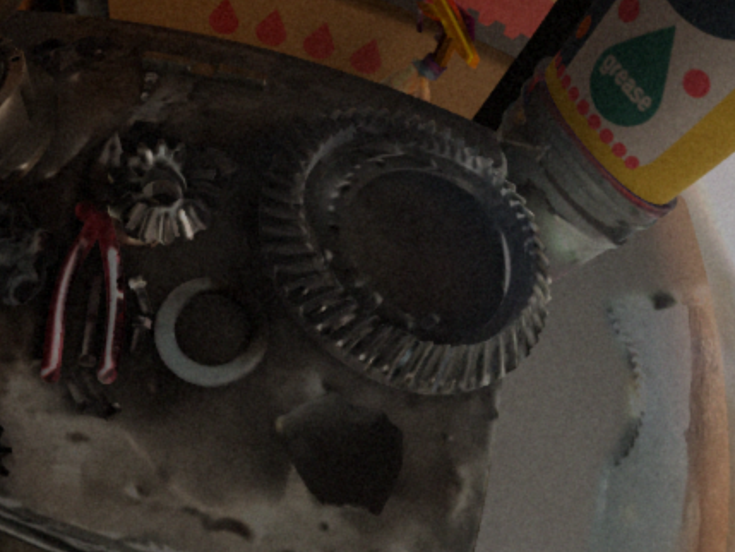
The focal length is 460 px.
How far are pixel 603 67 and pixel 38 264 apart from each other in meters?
0.763

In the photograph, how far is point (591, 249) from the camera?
2.781ft

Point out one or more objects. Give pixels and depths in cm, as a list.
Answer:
- flat washer (235, 369): 31.0 cm
- ring gear (511, 331): 37.9 cm
- flat grey polygon (316, 444): 30.8 cm
- grease container (701, 31): 45.8 cm
- crumpled grey rag (0, 263): 25.6 cm

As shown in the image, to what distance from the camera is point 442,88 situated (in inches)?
28.88

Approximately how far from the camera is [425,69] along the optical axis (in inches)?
22.88

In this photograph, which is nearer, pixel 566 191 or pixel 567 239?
pixel 566 191

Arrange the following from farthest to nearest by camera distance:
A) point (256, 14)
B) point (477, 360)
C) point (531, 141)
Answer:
1. point (531, 141)
2. point (256, 14)
3. point (477, 360)

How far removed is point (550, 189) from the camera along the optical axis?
30.52 inches

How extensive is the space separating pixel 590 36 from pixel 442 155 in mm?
415

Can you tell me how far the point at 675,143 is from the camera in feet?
1.935

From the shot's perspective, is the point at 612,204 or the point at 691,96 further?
the point at 612,204

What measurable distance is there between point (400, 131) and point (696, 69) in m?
0.458

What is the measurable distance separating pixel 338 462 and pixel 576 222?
0.665m

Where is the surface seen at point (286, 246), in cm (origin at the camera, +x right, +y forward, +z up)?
(-6.0, 34.2, 2.3)

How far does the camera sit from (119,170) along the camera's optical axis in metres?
0.293

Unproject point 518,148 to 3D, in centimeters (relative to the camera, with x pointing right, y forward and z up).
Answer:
(28.4, 81.0, 23.5)

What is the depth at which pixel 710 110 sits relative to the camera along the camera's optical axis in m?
0.521

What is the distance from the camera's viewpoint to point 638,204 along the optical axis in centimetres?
69.5
